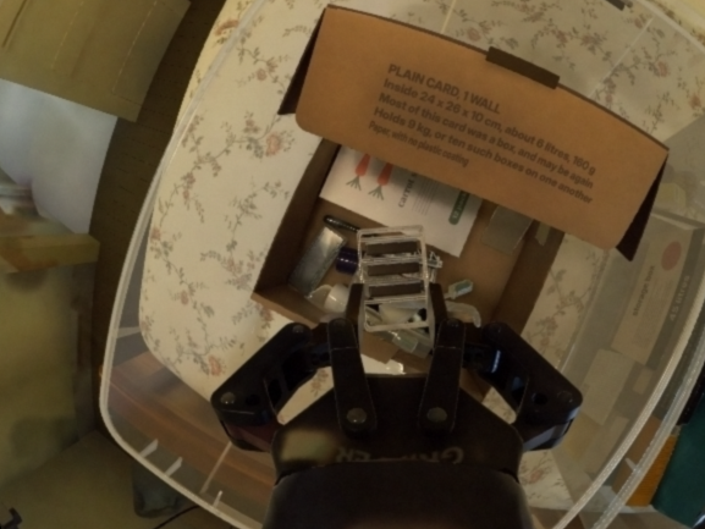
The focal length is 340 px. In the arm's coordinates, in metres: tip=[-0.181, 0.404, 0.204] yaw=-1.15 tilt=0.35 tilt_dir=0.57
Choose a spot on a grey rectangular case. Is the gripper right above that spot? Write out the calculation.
Grey rectangular case: at (319, 255)
Spot straight below the gripper: (406, 259)
Gap right in the image ~ -0.111 m
Gap up in the image ~ 0.002 m
Image right, in the arm's axes = (cos(yaw), sin(yaw)) = (cos(-1.15), sin(-1.15)) = (0.408, -0.913)
Image up, in the arm's axes = (-sin(yaw), cos(yaw)) = (0.913, 0.408)
Move = gap right * image right + gap up * image up = -0.111 * (0.408, -0.913) + 0.002 * (0.913, 0.408) = (-0.043, 0.102) m
Goal = tip + move = (-0.181, 0.404) + (-0.043, 0.102) = (-0.224, 0.506) m
Distance to move = sqrt((-0.043)**2 + 0.102**2) = 0.111 m
Lined up (within 0.02 m)? 0.111 >= 0.02, so no
